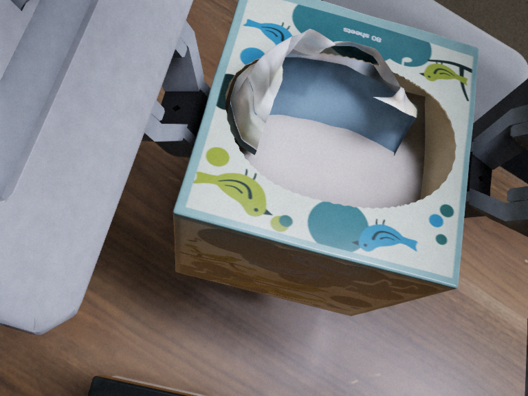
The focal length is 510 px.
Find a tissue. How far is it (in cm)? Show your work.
Position in the image: (372, 100)
Edge pixels: (232, 91), (404, 92)
Size in pixels = √((404 - 232)² + (92 - 91)²) = 172 px
Physical size ≈ 7.2 cm
Distance = focal length × physical size / size in pixels = 510 × 7.2 / 172 = 21.3 cm
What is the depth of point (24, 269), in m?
0.135
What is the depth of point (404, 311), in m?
0.393
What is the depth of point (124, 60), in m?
0.162
